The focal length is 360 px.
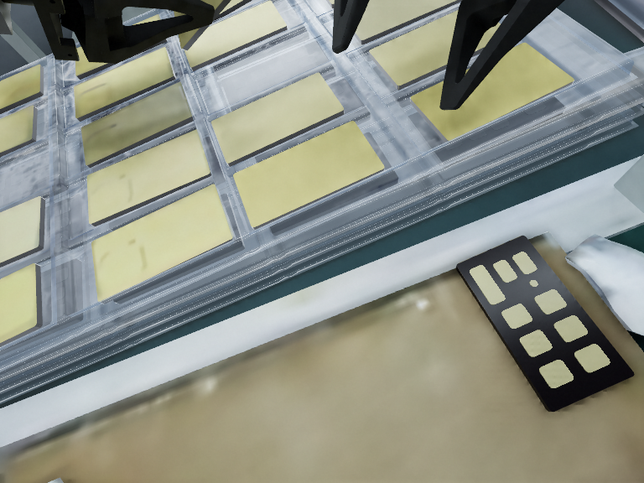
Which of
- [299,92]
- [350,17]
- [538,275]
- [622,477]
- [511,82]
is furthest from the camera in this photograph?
[299,92]

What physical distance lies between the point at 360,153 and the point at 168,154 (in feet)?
0.524

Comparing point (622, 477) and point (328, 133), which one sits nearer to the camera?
point (622, 477)

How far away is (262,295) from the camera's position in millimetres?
286

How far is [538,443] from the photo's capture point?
20.4 centimetres

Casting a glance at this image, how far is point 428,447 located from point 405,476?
0.021m

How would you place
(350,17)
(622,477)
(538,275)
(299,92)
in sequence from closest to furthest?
(350,17)
(622,477)
(538,275)
(299,92)

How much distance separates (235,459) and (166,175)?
0.212 metres

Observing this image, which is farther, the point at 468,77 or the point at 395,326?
the point at 395,326

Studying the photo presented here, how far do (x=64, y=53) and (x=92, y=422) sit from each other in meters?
0.252

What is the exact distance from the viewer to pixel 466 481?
0.664ft

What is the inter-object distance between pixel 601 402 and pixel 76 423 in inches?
13.58

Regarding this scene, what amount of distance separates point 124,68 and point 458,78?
33.3 cm

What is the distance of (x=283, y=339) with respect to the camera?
25.8 cm

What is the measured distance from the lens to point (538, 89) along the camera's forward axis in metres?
0.258

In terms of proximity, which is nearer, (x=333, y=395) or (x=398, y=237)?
(x=333, y=395)

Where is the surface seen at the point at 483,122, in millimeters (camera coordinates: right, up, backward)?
(115, 85, -254)

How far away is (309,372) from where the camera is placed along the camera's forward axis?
0.244 metres

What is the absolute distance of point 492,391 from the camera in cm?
22.0

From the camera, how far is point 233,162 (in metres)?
0.282

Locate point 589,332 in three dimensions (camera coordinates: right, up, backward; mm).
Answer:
(164, -56, -220)

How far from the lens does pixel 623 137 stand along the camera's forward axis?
291 millimetres

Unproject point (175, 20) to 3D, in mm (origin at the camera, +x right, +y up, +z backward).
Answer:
(-102, 154, -250)
